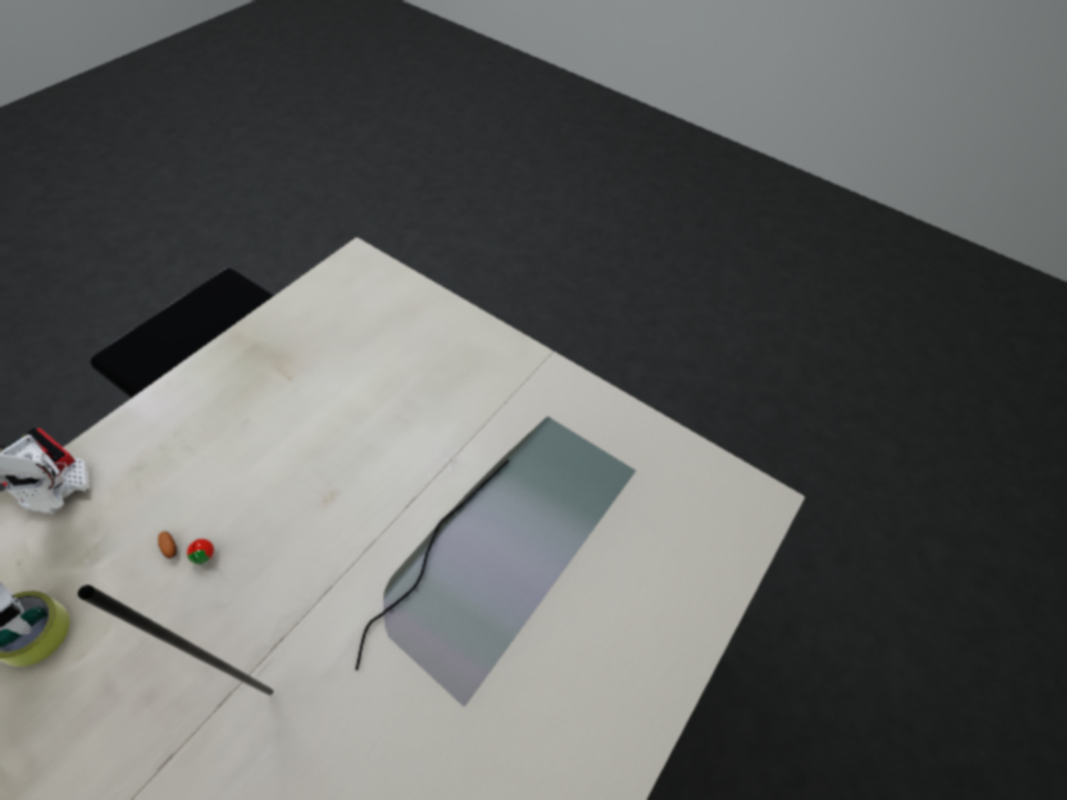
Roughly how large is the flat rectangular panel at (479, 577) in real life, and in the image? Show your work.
Physical span ≈ 49.6 cm
Edges: (417, 663), (582, 437)
Span in pixels = √((582 - 417)² + (663 - 437)²) = 280 px
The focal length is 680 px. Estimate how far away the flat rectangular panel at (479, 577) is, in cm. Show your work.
Distance from the camera = focal length × physical span / span in pixels = 680 × 49.6 / 280 = 120.5 cm
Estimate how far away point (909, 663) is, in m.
1.82
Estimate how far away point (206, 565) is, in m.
1.10
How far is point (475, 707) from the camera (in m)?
1.00
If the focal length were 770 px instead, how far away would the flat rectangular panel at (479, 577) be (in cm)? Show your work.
Distance from the camera = focal length × physical span / span in pixels = 770 × 49.6 / 280 = 136.4 cm
